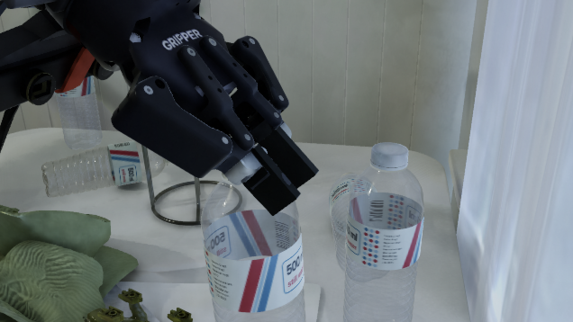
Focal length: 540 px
Looking through the camera, point (213, 260) is about 33.3 cm away.
The distance of the water bottle located at (382, 206) from the metal wire holder located at (149, 176) is about 39.6 cm.
From the viewpoint of this photo, the water bottle located at (382, 206) is 42.3 cm away.
Between point (61, 246) and the metal wire holder located at (149, 176), the one more in the foreground is point (61, 246).
Straight-line distance, point (250, 125) to point (61, 246): 29.6 cm.
Measured from the camera, point (250, 125) is 34.0 cm away.
